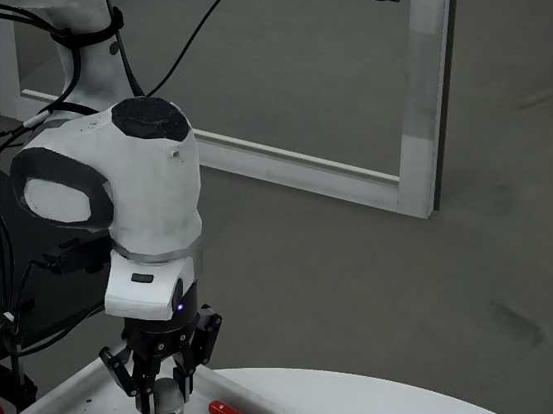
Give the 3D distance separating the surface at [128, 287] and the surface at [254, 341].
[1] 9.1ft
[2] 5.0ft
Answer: 2
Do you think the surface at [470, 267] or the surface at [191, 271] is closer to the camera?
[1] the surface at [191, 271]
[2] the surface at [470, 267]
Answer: 1
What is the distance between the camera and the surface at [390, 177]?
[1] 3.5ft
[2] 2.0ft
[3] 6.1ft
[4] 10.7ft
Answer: 4
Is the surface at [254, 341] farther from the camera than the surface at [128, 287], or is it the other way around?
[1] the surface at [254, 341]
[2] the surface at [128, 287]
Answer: 1
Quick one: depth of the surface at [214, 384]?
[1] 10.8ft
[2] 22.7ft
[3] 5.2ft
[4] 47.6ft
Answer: 3
